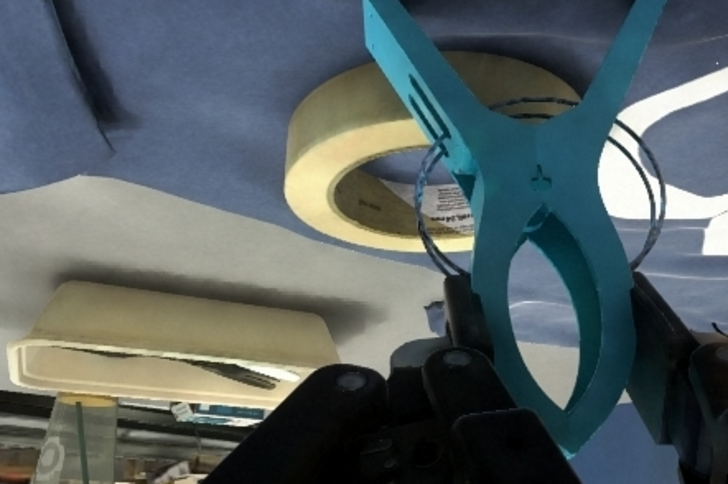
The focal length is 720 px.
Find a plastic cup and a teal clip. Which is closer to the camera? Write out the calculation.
Plastic cup: pixel (83, 418), depth: about 77.6 cm
Teal clip: pixel (526, 183), depth: about 16.3 cm
Compare the depths: 16.3 < 77.6
Closer: teal clip
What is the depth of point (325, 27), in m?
0.217
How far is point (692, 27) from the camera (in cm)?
20.6
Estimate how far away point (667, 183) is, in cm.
30.4
